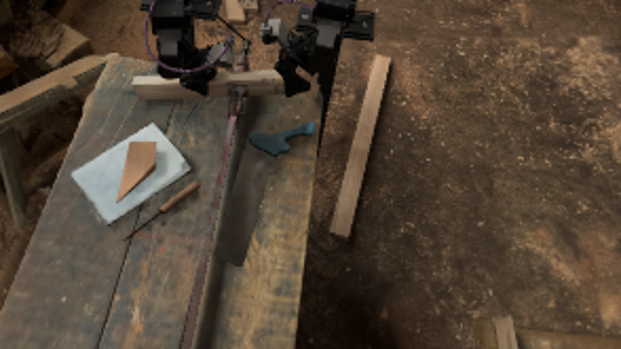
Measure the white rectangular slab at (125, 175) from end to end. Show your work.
True span ≈ 23.4 cm
Edge pixels: (88, 200), (172, 145)
Span in the image = sqrt((172 - 88)^2 + (200 - 145)^2) = 100 px
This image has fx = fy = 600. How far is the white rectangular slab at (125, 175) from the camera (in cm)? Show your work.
Distance = focal length * true span / span in the image = 600 * 23.4 / 100 = 140.4 cm
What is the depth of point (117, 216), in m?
1.344
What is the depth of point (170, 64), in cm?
130.3
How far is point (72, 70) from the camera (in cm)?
191.6
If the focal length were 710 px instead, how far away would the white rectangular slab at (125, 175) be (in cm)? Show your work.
Distance = focal length * true span / span in the image = 710 * 23.4 / 100 = 166.1 cm
